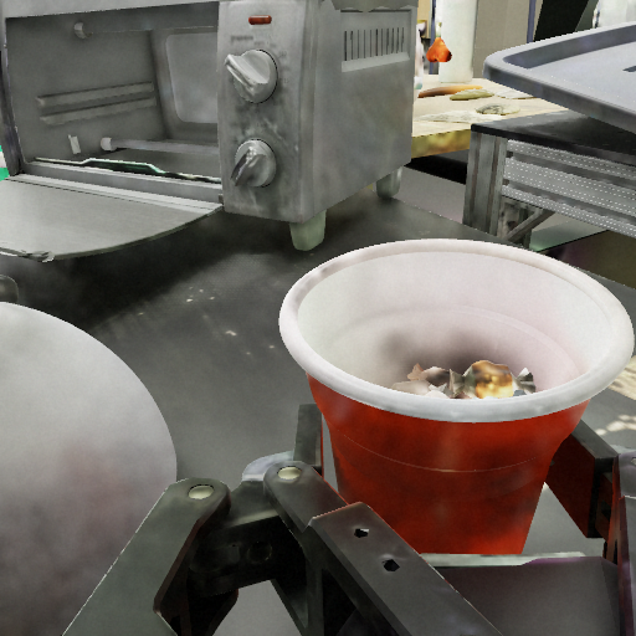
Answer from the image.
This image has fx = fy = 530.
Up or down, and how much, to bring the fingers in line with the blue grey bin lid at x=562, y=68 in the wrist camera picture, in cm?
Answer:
up: 16.5 centimetres
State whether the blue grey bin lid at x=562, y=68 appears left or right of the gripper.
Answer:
right
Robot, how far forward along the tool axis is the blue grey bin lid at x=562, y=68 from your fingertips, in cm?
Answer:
34.0 centimetres
